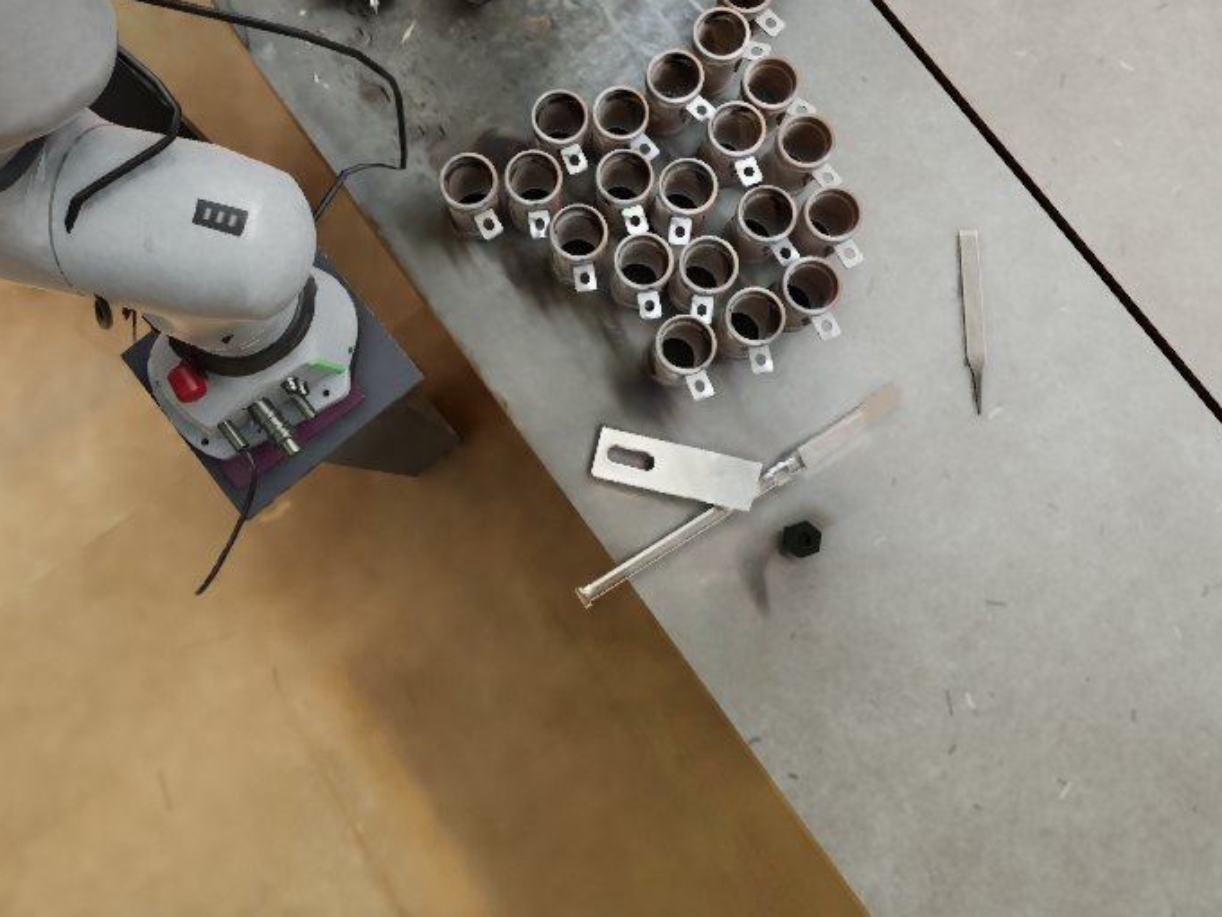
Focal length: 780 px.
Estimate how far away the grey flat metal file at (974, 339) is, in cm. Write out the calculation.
True size ≈ 19.6 cm
Opposite edges: (967, 230), (979, 414)
Size in the image = √((979 − 967)² + (414 − 230)²) = 184 px
Distance = focal length × true size ÷ size in the image = 780 × 19.6 ÷ 184 = 83.1 cm
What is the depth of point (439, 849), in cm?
163.5
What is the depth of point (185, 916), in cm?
163.3
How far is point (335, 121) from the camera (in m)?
0.870
